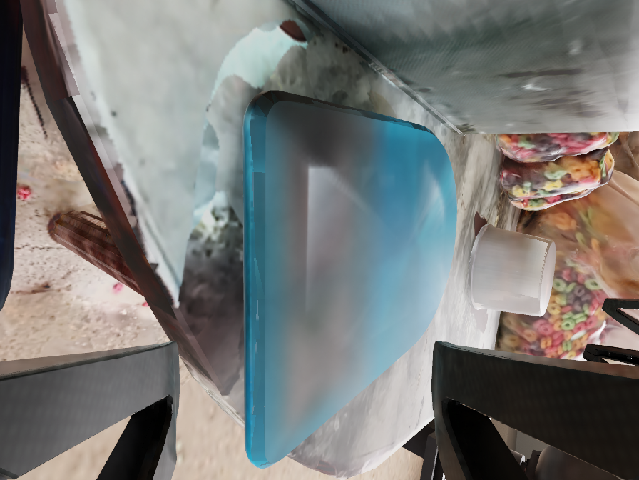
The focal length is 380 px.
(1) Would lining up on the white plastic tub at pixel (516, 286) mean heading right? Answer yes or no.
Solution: yes
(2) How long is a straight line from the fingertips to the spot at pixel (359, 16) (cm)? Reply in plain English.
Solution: 18.2 cm, roughly.
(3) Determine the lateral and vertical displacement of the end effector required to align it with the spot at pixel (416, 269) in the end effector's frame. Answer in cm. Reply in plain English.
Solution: Go 7.7 cm right and 2.0 cm down.
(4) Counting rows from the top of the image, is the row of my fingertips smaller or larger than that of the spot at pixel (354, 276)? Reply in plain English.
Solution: The row number is larger for the fingertips.
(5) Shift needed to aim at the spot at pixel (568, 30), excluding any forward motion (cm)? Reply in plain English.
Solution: Roughly 12.6 cm right and 10.6 cm up.
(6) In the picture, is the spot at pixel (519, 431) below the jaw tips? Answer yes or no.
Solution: Yes.
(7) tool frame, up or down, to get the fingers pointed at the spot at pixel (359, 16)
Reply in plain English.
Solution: It's up in the gripper's frame.
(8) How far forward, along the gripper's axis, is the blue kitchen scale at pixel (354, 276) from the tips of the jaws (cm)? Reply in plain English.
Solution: 10.7 cm in the pointing direction.
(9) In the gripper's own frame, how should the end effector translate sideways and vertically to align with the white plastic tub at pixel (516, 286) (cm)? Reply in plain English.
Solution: Move 24.9 cm right and 8.5 cm down.
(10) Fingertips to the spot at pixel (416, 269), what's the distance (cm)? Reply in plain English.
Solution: The gap is 18.0 cm.
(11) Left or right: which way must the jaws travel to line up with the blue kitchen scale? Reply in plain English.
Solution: Right, no doubt.
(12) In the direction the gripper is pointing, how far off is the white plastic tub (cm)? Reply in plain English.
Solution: Roughly 33.8 cm ahead of the tips.
